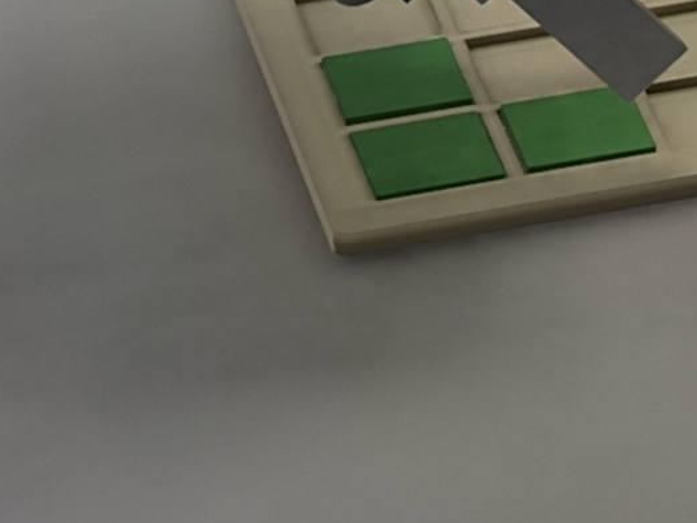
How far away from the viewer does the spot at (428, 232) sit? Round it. That's 4 ft.
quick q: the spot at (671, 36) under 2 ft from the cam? no
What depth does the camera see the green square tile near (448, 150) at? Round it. About 4 ft from the camera.
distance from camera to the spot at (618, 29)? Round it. Close to 4 ft.
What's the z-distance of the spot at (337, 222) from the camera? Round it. Depth: 4 ft.
